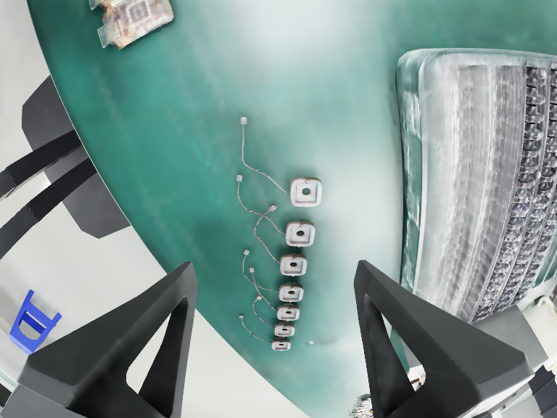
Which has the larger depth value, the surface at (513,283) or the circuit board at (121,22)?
Checking the surface at (513,283) against the circuit board at (121,22), the farther from the camera turns out to be the surface at (513,283).
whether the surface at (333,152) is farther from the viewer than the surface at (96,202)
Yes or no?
no
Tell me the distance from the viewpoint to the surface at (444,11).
The z-distance from the camera to the surface at (444,11) is 137 mm.
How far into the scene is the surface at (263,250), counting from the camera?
From the lens, the surface at (263,250) is about 250 mm away.
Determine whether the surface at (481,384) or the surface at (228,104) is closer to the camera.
Of the surface at (481,384) and the surface at (228,104), the camera is closer to the surface at (481,384).
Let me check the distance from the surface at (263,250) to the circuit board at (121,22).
A straight line from the surface at (263,250) to the circuit board at (121,22) would be 232 mm long.
